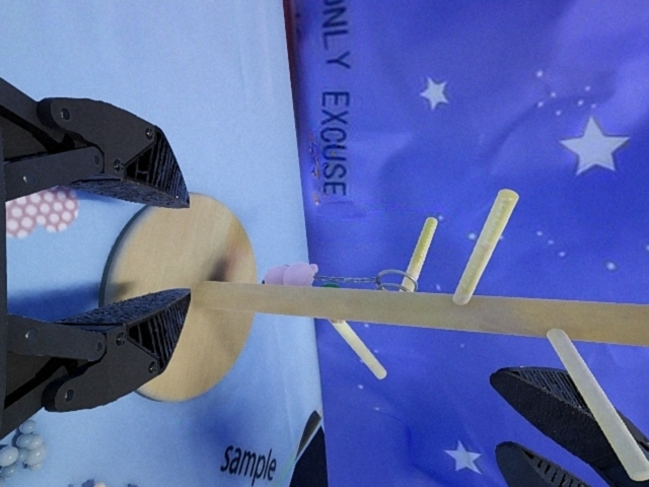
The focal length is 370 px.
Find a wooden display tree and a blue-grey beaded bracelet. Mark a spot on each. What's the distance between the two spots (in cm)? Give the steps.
Wooden display tree: at (222, 290), depth ≈ 24.7 cm
Blue-grey beaded bracelet: at (34, 450), depth ≈ 16.4 cm
Offset across the image ≈ 8.5 cm
Depth offset = 24.7 - 16.4 = 8.3 cm
Straight-line distance = √(offset across the image² + depth offset²) = √(8.5² + 8.3²) = 11.9 cm
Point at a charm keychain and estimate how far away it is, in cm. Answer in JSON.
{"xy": [306, 274], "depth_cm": 24.6}
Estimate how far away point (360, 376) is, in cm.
45.6
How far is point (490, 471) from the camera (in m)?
0.404
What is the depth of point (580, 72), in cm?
31.6
